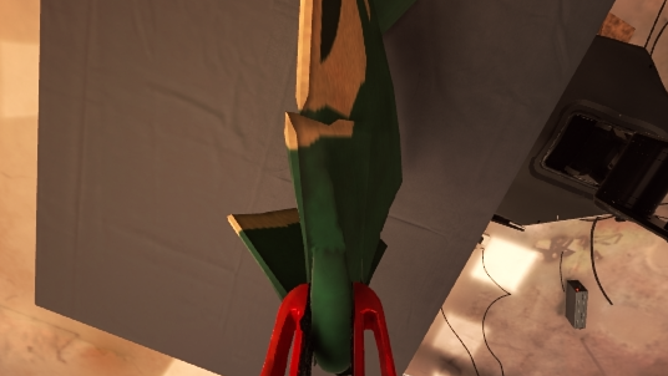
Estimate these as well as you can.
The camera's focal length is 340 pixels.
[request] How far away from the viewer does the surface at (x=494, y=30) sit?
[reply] From the viewpoint of this photo, the surface at (x=494, y=30) is 53.8 centimeters away.
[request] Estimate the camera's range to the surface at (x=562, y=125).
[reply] From the look of it, the surface at (x=562, y=125) is 107.4 centimeters from the camera.
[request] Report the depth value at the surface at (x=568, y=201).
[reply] In camera coordinates, the surface at (x=568, y=201) has a depth of 115.0 centimeters.
